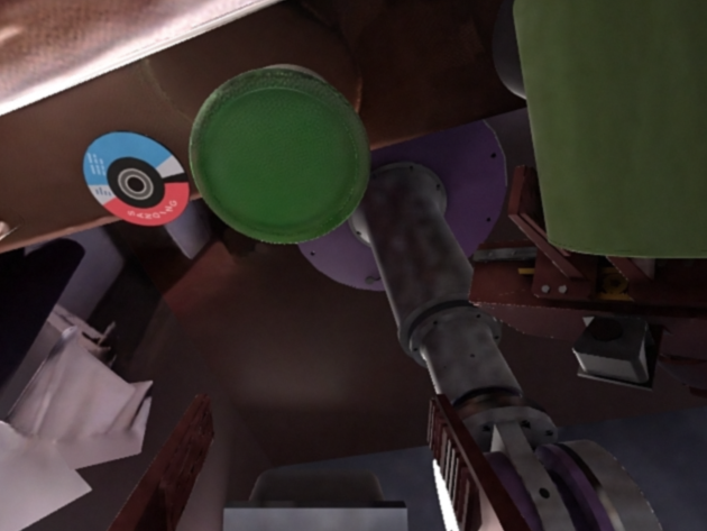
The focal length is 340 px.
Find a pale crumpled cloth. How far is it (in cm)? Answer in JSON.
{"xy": [57, 409], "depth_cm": 52.5}
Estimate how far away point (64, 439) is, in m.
0.52
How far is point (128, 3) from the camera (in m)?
0.11
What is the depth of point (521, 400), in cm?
37.8
